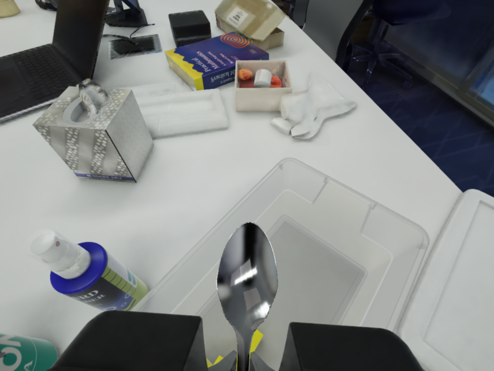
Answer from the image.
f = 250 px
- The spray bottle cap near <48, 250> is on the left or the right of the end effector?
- left
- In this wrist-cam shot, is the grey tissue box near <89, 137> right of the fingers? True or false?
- false
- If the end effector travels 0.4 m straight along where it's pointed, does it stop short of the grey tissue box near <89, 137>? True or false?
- false
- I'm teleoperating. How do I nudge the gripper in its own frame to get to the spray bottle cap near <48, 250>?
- left 0.151 m, up 0.029 m and forward 0.057 m
